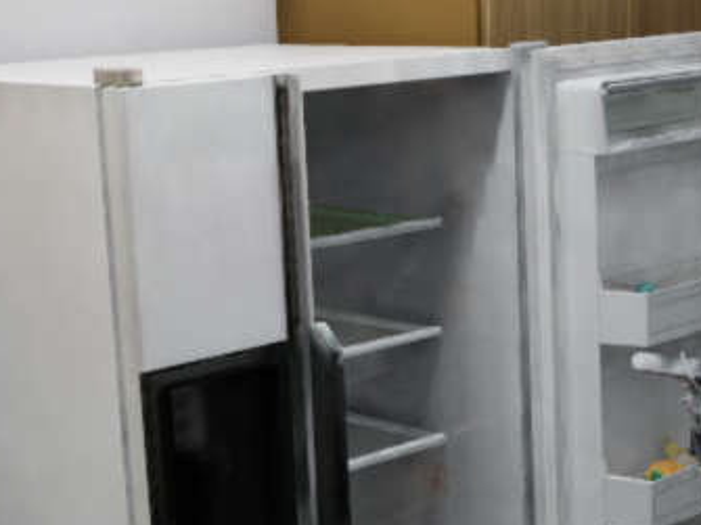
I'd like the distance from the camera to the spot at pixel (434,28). roughly 306 cm
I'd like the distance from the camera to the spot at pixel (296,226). roughly 250 cm
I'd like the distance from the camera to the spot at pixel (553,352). roughly 291 cm
